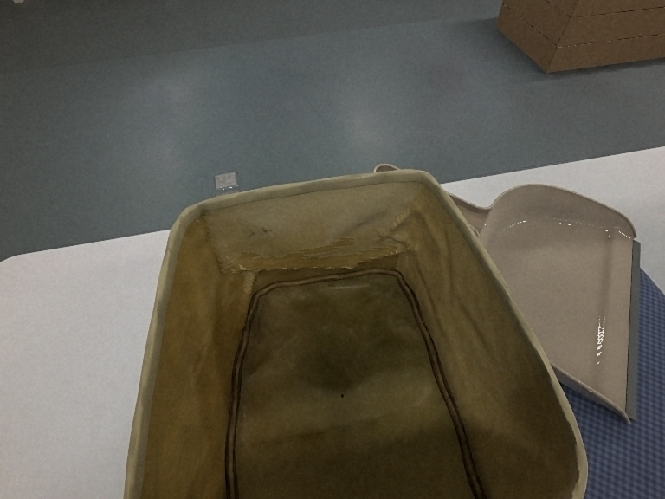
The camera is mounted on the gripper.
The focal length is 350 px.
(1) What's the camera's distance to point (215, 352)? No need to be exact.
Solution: The z-distance from the camera to point (215, 352) is 12 in.
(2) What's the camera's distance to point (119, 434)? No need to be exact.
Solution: The z-distance from the camera to point (119, 434) is 14 in.
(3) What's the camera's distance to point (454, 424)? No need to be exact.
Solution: The z-distance from the camera to point (454, 424) is 12 in.
